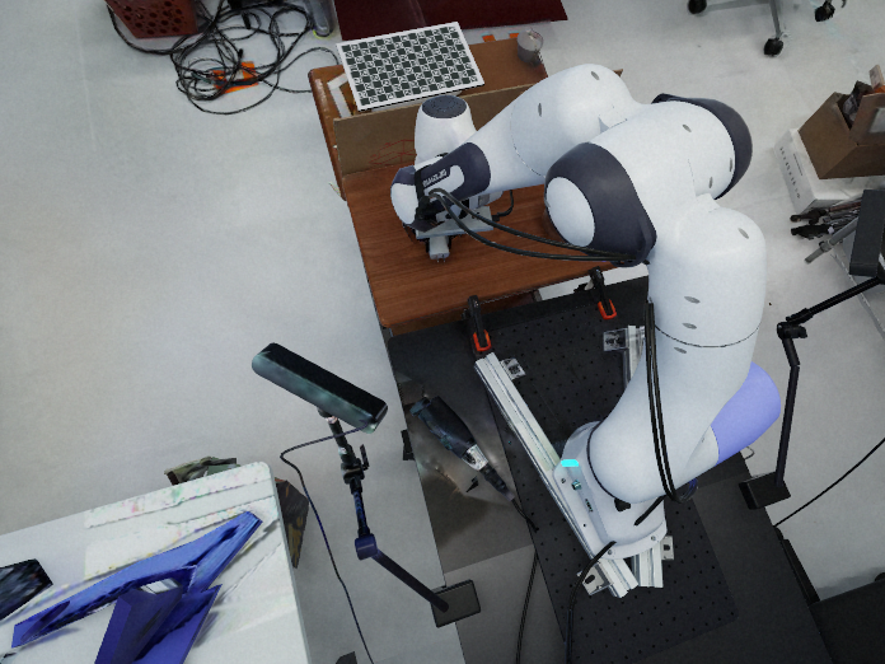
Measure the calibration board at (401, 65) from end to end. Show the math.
Physical size ≈ 29.8 cm
Endpoints: (347, 77), (470, 52)
Apparent size = √((470 − 347)² + (77 − 52)²) = 126 px
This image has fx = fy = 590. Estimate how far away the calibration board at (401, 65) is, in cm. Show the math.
Depth = focal length × physical size / apparent size = 590 × 29.8 / 126 = 139.5 cm
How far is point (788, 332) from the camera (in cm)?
107.5
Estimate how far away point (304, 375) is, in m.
0.717
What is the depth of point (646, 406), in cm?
64.5
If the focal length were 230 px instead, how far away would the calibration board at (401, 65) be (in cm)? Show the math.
Depth = focal length × physical size / apparent size = 230 × 29.8 / 126 = 54.4 cm
